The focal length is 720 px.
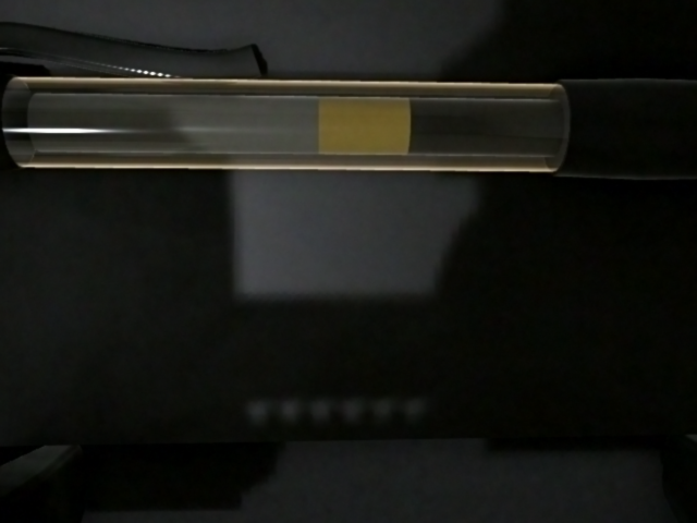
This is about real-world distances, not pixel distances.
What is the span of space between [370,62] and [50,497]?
0.222ft

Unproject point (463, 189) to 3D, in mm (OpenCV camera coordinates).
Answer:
(14, -9, 88)

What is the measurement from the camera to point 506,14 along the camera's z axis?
0.082 m

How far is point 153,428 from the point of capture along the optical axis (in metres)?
0.094

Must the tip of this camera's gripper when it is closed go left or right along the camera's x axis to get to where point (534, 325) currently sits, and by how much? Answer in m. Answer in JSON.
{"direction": "right", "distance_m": 0.019}

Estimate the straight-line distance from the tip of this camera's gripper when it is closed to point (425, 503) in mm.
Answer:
13

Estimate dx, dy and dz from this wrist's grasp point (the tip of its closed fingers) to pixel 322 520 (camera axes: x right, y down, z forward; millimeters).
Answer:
(-9, 10, 7)

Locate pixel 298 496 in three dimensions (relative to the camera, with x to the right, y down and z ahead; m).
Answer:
(-0.008, 0.037, 0.114)

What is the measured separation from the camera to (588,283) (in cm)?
9.1

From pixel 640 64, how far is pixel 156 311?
0.215 ft

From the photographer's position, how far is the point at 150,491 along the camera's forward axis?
113 millimetres

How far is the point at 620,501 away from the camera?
0.381 feet

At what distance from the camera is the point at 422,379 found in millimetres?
94

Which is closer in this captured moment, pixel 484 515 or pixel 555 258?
pixel 555 258

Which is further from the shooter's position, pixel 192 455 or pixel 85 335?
pixel 192 455

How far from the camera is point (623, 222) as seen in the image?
89mm

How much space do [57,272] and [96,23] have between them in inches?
1.19

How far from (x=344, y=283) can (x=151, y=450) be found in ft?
0.148

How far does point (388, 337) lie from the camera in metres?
0.092

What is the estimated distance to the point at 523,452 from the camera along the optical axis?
0.372 ft

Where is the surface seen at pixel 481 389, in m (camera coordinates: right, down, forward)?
(0.018, 0.017, 0.094)

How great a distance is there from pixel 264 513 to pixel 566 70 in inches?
3.14
